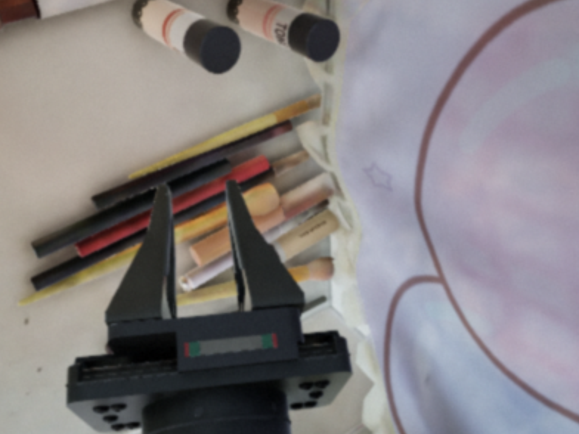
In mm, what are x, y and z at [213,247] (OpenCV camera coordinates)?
(-48, 19, 375)

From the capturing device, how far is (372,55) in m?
0.31

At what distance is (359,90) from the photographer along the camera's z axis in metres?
0.32

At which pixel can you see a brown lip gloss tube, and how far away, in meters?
(3, 9), 0.248 meters

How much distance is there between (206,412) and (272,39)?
178 mm

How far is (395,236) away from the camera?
0.36 m

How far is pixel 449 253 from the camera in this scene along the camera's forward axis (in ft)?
1.02

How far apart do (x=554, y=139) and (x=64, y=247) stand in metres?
0.24

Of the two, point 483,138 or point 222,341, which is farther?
point 483,138

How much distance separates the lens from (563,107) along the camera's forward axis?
0.738ft

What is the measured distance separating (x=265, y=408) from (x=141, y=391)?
0.04 meters

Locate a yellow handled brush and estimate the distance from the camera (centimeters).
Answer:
[324, 267], 44.4 centimeters

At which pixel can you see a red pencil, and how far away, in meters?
(251,167), 0.369 meters

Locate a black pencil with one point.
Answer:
(112, 216)

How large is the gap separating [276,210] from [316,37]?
5.73 inches

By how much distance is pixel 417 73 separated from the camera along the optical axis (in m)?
0.28

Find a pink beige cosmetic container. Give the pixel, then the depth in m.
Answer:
(256, 11), 0.299 m

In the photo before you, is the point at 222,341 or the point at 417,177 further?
the point at 417,177

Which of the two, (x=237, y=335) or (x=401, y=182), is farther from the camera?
(x=401, y=182)

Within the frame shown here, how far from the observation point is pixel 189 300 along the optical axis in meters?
0.39

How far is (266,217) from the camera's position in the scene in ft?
1.28

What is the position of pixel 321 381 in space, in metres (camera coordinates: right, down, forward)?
(0.012, 0.061, 0.224)
